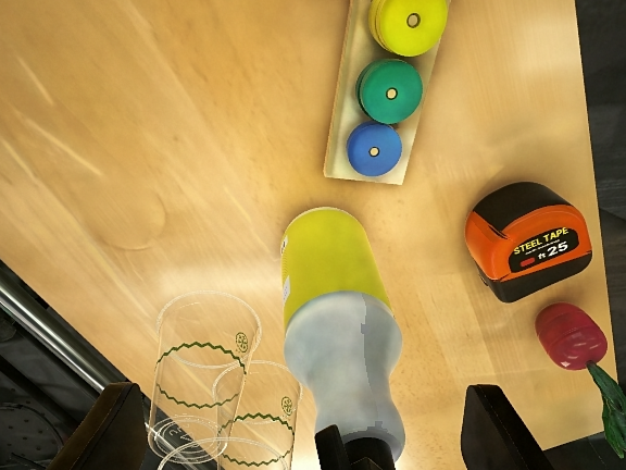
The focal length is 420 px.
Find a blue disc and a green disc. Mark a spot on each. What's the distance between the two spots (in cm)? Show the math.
Blue disc: pixel (358, 161), depth ≈ 28.7 cm
Green disc: pixel (404, 91), depth ≈ 25.5 cm
Gap in the image plane ≈ 4.5 cm
Depth gap = 28.7 − 25.5 = 3.2 cm
Straight-line distance = √(gap in the image plane² + depth gap²) = √(4.5² + 3.2²) = 5.5 cm
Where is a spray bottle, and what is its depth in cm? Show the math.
Position in the image: (339, 296)
Opposite edges: (284, 337), (401, 333)
Size in pixels = √((401 − 284)² + (337 − 333)²) = 117 px
Actual size ≈ 6.4 cm
Depth = focal length × actual size ÷ size in pixels = 420 × 6.4 ÷ 117 = 23.0 cm
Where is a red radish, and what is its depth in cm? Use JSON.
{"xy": [578, 345], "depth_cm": 35.8}
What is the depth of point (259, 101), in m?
0.283
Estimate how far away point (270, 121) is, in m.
0.290
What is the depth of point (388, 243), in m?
0.349
